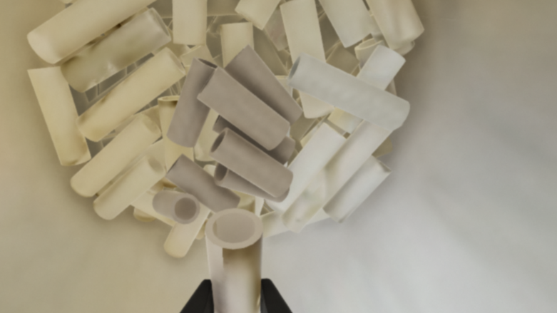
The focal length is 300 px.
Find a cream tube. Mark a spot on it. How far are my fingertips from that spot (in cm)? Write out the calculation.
Where the fingertips would meet: pixel (236, 292), depth ≈ 10.5 cm
Cream tube: pixel (134, 90), depth ≈ 16.3 cm
Forward = object depth - fingertip depth = 16.3 - 10.5 = 5.8 cm
Right of the fingertips ≈ -5.6 cm
Down from the fingertips ≈ -8.7 cm
Distance = sqrt(forward^2 + right^2 + down^2) = sqrt(5.8^2 + (-5.6)^2 + (-8.7)^2) = 11.9 cm
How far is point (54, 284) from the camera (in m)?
0.16
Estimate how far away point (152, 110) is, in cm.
19.0
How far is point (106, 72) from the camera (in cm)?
16.2
